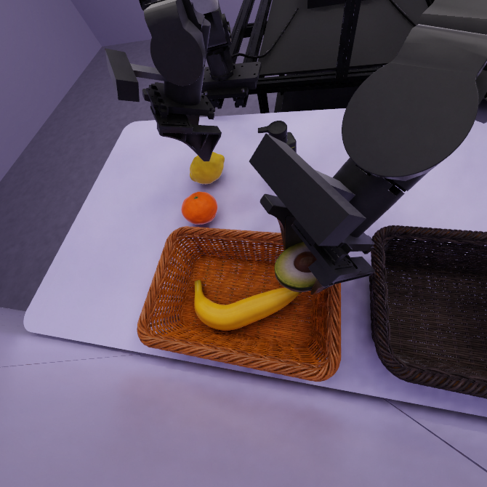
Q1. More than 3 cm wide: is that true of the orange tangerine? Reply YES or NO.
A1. YES

